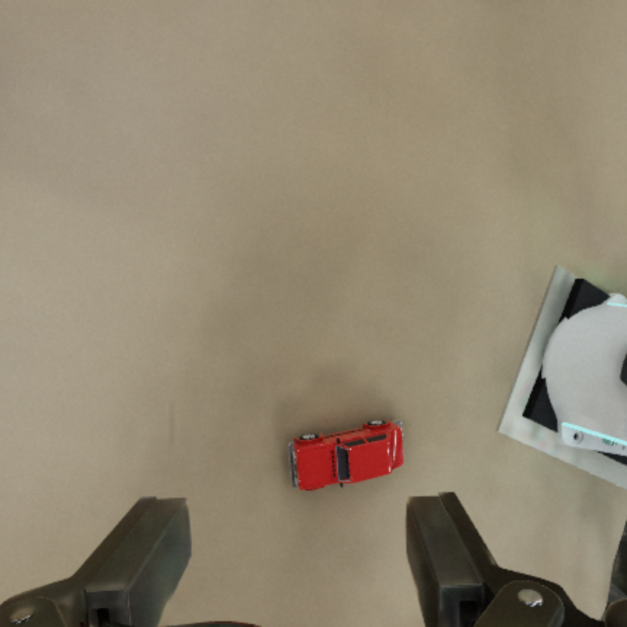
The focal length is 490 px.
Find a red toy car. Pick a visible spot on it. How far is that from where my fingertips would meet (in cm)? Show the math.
Where the fingertips would meet: at (301, 508), depth ≈ 16.7 cm
Red toy car: at (320, 457), depth ≈ 43.8 cm
Ahead = object depth − fingertip depth = 43.8 − 16.7 = 27.1 cm
Right of the fingertips ≈ 0.0 cm
Down from the fingertips ≈ 6.3 cm
Total distance = √(ahead² + right² + down²) = √(27.1² + 0.0² + 6.3²) = 27.8 cm
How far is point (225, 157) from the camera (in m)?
0.419
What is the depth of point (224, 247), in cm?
42.3
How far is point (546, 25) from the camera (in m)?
0.535
